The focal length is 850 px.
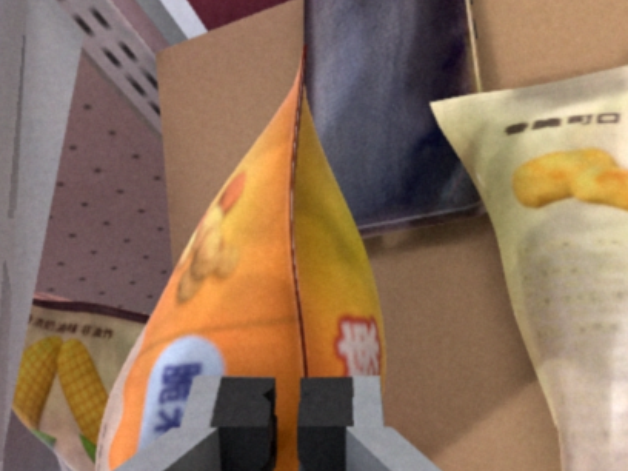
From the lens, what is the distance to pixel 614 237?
0.789 feet

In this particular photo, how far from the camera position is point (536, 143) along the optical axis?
27.4 centimetres

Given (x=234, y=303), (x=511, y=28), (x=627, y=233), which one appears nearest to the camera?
(x=234, y=303)

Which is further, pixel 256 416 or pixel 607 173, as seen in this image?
pixel 607 173

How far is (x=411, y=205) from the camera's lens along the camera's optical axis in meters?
0.339

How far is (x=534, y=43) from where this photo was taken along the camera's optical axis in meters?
0.366

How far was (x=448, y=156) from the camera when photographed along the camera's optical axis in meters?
0.344

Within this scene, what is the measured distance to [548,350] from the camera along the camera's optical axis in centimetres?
24.2

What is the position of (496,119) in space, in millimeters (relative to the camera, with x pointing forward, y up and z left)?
(300, 41, -65)

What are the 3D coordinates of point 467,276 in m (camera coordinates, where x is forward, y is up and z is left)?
(0.333, -0.016, -0.060)

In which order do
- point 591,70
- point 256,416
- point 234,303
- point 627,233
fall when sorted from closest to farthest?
point 256,416, point 234,303, point 627,233, point 591,70

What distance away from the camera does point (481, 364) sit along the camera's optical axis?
31.7 centimetres

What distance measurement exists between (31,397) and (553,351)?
1.063ft

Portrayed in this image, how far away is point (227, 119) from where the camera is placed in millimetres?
405

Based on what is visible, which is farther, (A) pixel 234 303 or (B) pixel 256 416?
(A) pixel 234 303

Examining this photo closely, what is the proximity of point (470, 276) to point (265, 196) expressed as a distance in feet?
0.529

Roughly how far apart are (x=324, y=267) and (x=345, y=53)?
0.726 ft

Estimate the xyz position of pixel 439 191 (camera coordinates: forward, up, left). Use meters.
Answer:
(0.337, 0.017, -0.050)

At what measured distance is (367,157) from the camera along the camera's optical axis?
1.173 feet

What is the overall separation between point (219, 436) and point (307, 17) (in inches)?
11.79

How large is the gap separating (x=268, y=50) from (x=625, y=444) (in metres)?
0.267

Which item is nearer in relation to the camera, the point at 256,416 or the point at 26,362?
the point at 256,416

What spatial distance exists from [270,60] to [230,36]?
3.0cm
